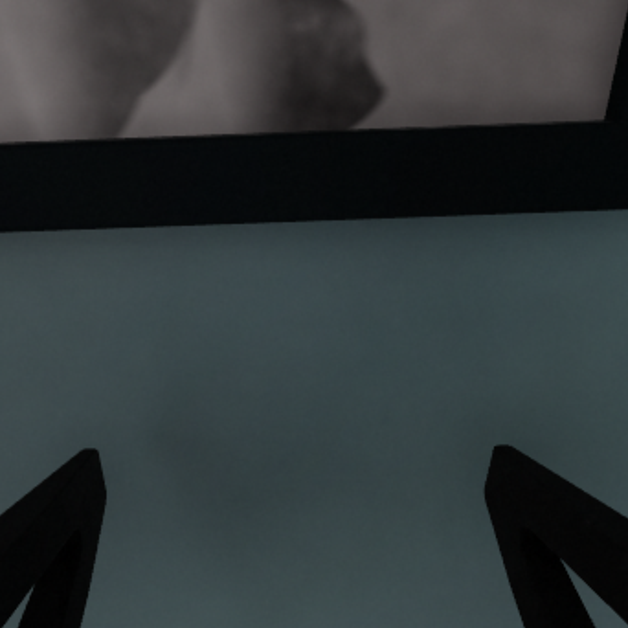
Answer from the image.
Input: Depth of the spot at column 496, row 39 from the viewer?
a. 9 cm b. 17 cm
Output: a
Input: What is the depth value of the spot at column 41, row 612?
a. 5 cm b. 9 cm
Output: b
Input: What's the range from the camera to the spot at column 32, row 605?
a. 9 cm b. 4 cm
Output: a
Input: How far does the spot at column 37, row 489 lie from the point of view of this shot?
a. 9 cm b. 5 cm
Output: a
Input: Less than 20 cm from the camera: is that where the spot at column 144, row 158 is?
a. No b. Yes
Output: b
